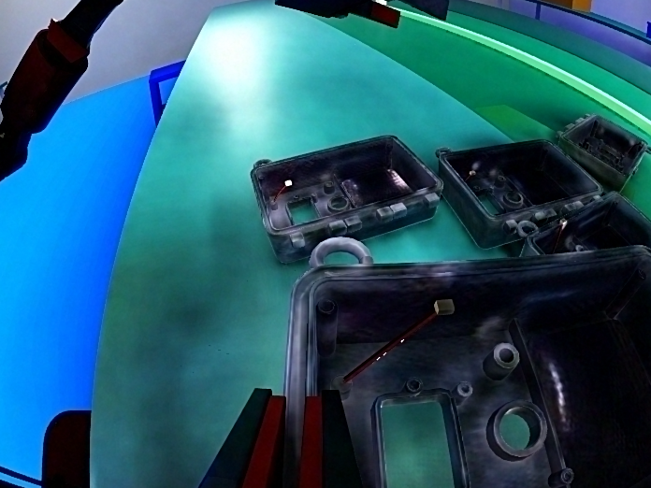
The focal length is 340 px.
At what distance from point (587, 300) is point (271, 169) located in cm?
24.8

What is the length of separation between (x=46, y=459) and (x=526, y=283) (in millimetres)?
824

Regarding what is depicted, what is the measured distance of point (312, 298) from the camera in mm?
81

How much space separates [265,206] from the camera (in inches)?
9.51

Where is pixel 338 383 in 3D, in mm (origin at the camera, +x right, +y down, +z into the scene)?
(4, 40, 90)

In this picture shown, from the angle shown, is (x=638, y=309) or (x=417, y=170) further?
(x=417, y=170)

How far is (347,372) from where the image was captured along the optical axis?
0.100m

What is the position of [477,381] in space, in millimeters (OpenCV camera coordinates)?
(48, 45, 95)

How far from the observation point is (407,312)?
0.319 feet

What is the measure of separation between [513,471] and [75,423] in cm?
75.6

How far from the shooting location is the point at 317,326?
9.3 cm

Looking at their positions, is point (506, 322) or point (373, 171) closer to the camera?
point (506, 322)

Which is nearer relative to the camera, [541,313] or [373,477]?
[373,477]

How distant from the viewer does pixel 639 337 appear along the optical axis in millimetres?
91

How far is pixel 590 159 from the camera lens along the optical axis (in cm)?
26.5

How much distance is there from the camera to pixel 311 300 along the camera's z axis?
8.1 cm

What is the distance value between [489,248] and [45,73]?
1.382ft
